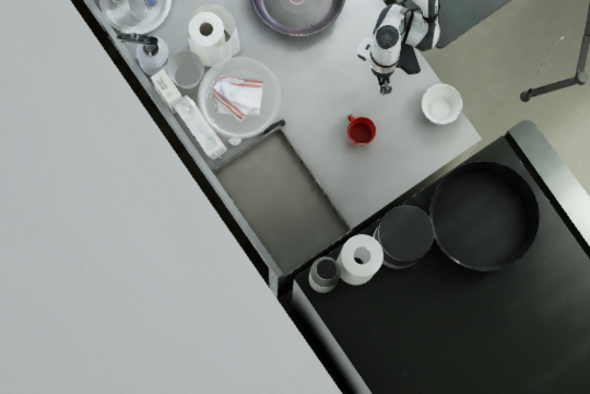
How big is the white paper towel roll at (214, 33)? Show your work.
True size ≈ 15.2 cm
Edge pixels: (188, 40), (237, 29)
Size in pixels = sqrt((237 - 188)^2 + (40 - 29)^2) = 50 px
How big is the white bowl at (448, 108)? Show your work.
True size ≈ 12.9 cm
Edge pixels: (421, 104), (462, 104)
Size in pixels = 462 - 421 = 41 px
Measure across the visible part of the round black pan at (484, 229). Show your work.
True size ≈ 27.9 cm
Edge pixels: (484, 161), (484, 271)
Size in pixels = 271 - 161 = 110 px
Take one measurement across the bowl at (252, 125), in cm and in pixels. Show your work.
True size ≈ 26.0 cm
Edge pixels: (198, 97), (280, 97)
Size in pixels = 280 - 198 = 82 px
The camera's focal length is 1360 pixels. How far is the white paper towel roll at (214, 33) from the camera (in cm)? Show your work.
Depth = focal length * true size / size in pixels = 1360 * 15.2 / 50 = 413.4 cm
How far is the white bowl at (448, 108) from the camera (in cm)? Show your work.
Depth = focal length * true size / size in pixels = 1360 * 12.9 / 41 = 427.9 cm
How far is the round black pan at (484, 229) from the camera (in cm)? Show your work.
Depth = focal length * true size / size in pixels = 1360 * 27.9 / 110 = 344.9 cm
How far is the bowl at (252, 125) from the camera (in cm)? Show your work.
Depth = focal length * true size / size in pixels = 1360 * 26.0 / 82 = 431.2 cm
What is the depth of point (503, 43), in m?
5.37
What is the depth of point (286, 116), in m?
4.35
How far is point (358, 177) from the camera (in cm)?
433.9
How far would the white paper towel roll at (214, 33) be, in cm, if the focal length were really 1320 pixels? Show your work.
Depth = focal length * true size / size in pixels = 1320 * 15.2 / 50 = 401.3 cm
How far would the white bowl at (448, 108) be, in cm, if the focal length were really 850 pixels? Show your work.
Depth = focal length * true size / size in pixels = 850 * 12.9 / 41 = 267.4 cm
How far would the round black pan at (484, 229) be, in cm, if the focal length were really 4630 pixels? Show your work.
Depth = focal length * true size / size in pixels = 4630 * 27.9 / 110 = 1174.3 cm
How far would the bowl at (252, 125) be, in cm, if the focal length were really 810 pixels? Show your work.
Depth = focal length * true size / size in pixels = 810 * 26.0 / 82 = 256.8 cm
